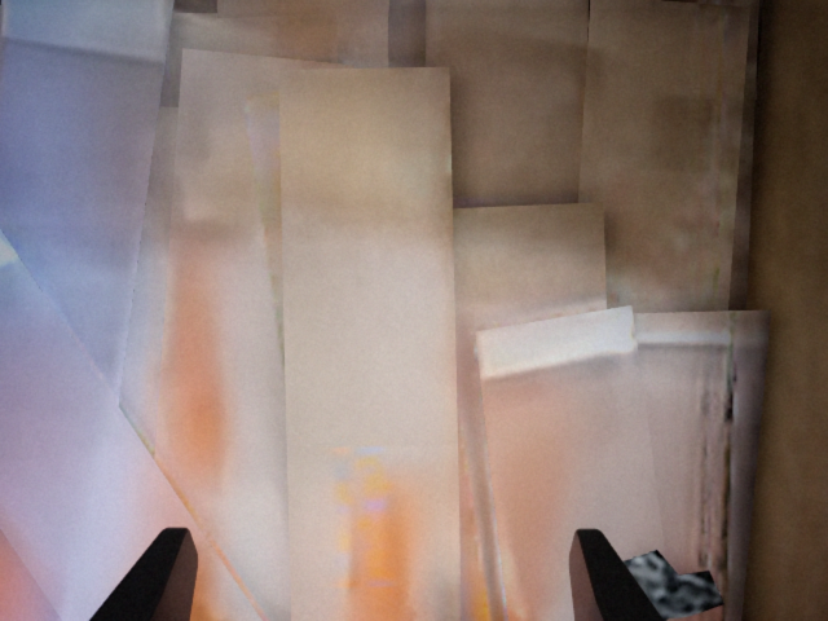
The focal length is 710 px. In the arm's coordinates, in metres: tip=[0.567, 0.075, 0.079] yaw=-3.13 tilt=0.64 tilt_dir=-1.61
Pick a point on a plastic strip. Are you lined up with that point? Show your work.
Plastic strip: pixel (401, 485)
Going straight down, the gripper lands at: (384, 452)
Error right in the picture ~ 0.005 m
Error up in the picture ~ -0.009 m
Picture right, in the arm's axes = (cos(yaw), sin(yaw)) = (cos(-3.13), sin(-3.13)) = (-1.000, -0.012)
Picture up, in the arm's axes = (-sin(yaw), cos(yaw)) = (0.012, -1.000)
Move = error right * picture right + error up * picture up = 0.005 * (-1.000, -0.012) + (-0.009) * (0.012, -1.000) = (-0.005, 0.009) m
New position = tip + move = (0.567, 0.075) + (-0.005, 0.009) = (0.562, 0.084) m
Length of the move = sqrt((-0.005)**2 + 0.009**2) = 0.010 m
Lined up (within 0.02 m)? 0.010 < 0.02, so yes
